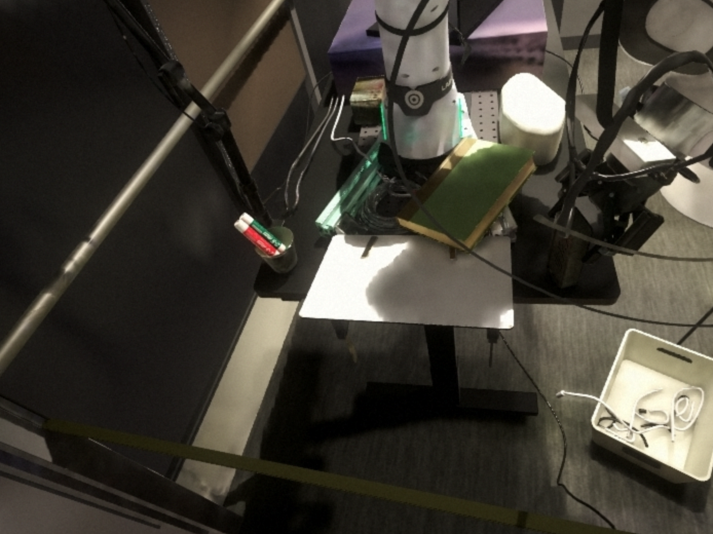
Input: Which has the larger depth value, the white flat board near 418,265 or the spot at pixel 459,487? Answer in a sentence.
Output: Measured from the camera, the farther of the white flat board near 418,265 and the spot at pixel 459,487 is the spot at pixel 459,487.
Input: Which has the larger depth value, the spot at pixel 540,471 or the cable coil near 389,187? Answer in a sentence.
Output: Measured from the camera, the farther of the spot at pixel 540,471 and the cable coil near 389,187 is the spot at pixel 540,471.
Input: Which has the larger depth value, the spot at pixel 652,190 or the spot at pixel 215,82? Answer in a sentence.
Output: Measured from the camera, the farther of the spot at pixel 652,190 and the spot at pixel 215,82 is the spot at pixel 215,82.
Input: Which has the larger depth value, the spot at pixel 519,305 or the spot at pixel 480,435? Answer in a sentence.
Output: Measured from the camera, the farther of the spot at pixel 519,305 and the spot at pixel 480,435 is the spot at pixel 519,305.
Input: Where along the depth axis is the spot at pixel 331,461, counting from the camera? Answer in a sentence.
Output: The depth of the spot at pixel 331,461 is 1.56 metres.
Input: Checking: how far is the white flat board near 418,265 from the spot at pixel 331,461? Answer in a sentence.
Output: In the real scene, the white flat board near 418,265 and the spot at pixel 331,461 are separated by 1.11 metres, point to point.
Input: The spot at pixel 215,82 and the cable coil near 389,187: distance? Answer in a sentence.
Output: The distance from the spot at pixel 215,82 to the cable coil near 389,187 is 0.95 metres.
